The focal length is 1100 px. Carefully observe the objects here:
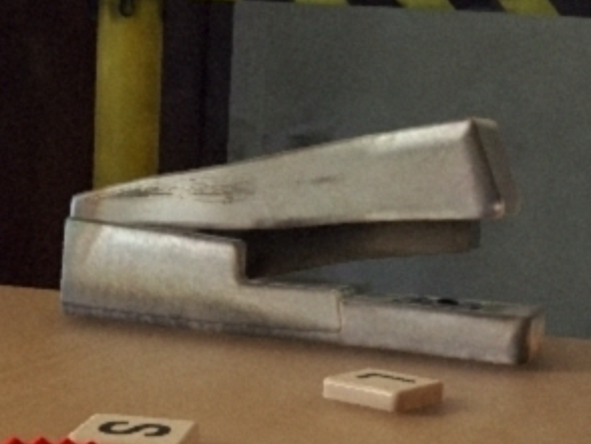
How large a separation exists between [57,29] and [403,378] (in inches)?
47.82

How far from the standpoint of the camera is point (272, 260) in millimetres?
306

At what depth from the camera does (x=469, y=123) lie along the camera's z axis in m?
0.283

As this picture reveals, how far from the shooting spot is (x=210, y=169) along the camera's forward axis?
306 millimetres

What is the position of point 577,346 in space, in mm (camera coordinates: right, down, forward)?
(80, 36, 322)

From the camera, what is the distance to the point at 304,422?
0.208 meters

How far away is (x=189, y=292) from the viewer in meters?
0.306

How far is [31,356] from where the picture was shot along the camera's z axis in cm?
25.9

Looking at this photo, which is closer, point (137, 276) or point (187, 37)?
point (137, 276)

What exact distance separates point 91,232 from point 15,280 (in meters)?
1.029

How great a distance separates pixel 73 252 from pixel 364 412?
131 millimetres

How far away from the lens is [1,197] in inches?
49.84

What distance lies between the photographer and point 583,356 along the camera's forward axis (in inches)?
11.98

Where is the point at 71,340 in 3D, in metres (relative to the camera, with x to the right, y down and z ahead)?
(-0.059, 0.031, 0.285)

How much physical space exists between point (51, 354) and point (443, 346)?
3.90 inches
